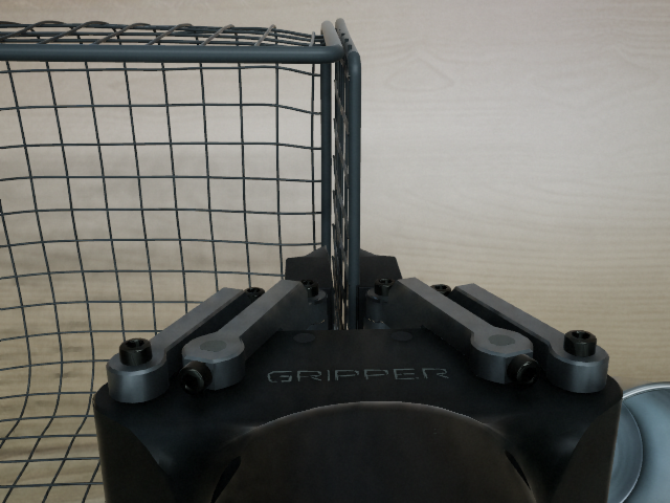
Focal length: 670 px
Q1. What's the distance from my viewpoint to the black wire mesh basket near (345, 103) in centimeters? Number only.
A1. 17.3

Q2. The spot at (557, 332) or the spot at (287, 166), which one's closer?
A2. spot at (557, 332)

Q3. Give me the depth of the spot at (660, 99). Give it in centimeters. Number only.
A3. 31.6

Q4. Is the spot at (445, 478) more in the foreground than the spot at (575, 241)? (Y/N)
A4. Y.

